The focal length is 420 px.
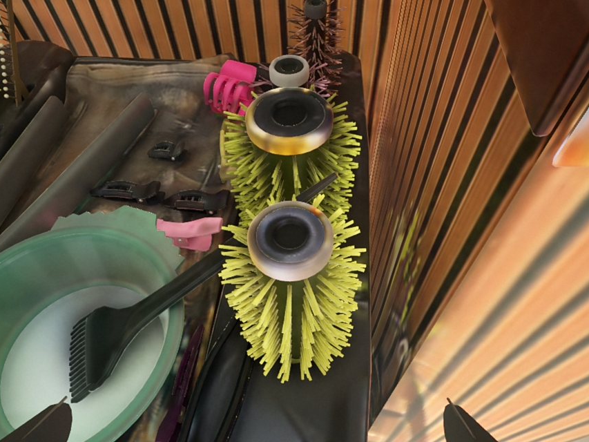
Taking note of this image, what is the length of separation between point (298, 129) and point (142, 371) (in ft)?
0.519

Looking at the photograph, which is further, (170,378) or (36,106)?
(36,106)

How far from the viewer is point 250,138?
189 millimetres

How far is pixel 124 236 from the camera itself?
0.778ft

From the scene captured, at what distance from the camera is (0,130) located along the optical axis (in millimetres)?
344

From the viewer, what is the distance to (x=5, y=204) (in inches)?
12.18

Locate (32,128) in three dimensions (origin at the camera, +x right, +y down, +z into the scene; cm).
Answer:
(-21.3, -7.5, 33.6)

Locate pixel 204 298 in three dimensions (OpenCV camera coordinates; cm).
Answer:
(-5.9, 5.0, 27.1)

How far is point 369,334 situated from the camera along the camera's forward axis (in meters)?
0.227

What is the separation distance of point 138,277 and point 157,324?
0.100 ft

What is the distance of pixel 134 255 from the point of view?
0.238 m

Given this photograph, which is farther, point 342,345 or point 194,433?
point 342,345

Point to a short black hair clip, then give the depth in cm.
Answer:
[172, 150], 34.2 cm

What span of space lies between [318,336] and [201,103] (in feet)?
0.899

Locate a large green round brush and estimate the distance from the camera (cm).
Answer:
(282,157), 18.6 cm

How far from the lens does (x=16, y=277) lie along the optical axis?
0.778ft

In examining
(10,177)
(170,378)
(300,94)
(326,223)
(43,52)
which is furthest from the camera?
(43,52)

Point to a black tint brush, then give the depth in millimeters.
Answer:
(111, 338), 219 millimeters

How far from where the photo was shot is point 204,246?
29.1 cm

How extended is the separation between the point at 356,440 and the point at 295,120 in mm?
151
